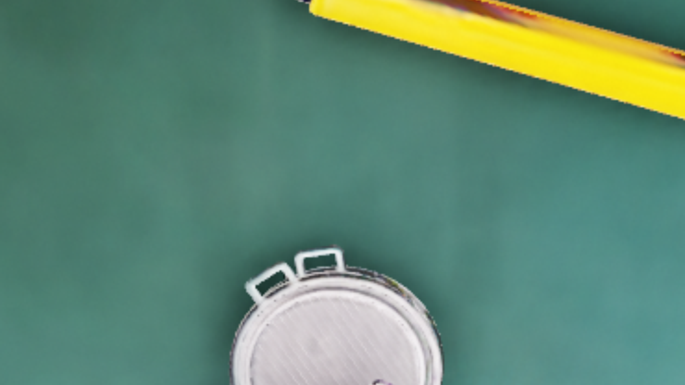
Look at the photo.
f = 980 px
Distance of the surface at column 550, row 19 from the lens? ~17.3 cm
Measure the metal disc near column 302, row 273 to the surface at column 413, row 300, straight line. ~2.2 cm
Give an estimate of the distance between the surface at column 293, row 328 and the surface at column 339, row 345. ~1.0 cm
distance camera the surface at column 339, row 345 ~19.4 cm
